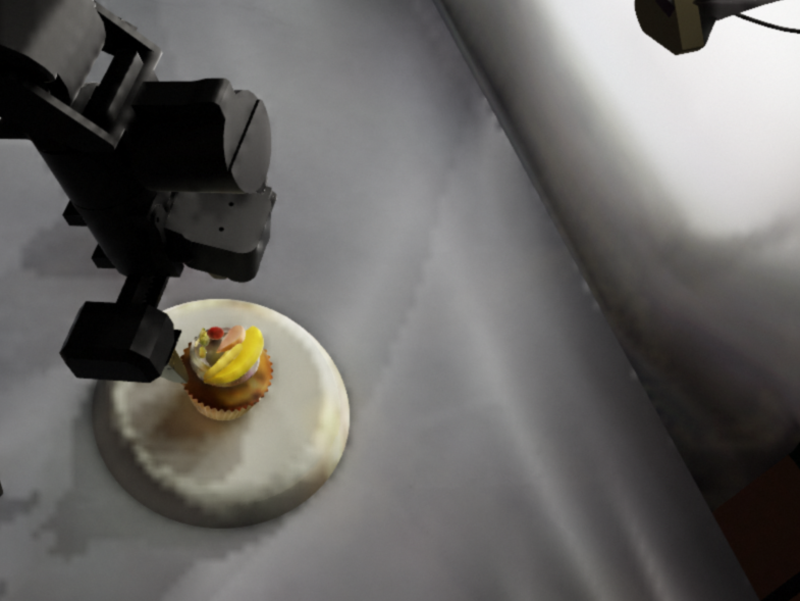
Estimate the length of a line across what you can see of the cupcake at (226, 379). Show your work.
Actual size: about 6.9 cm
Edges: (226, 327), (226, 420)
Size in the image = 420 - 327 = 93 px
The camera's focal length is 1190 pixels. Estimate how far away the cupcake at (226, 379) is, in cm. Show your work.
Depth = focal length * actual size / size in the image = 1190 * 6.9 / 93 = 88.3 cm
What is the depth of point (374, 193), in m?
1.064
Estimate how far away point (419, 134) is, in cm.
111.1
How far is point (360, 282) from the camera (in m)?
1.012
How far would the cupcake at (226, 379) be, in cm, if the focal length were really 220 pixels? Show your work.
Depth = focal length * actual size / size in the image = 220 * 6.9 / 93 = 16.3 cm
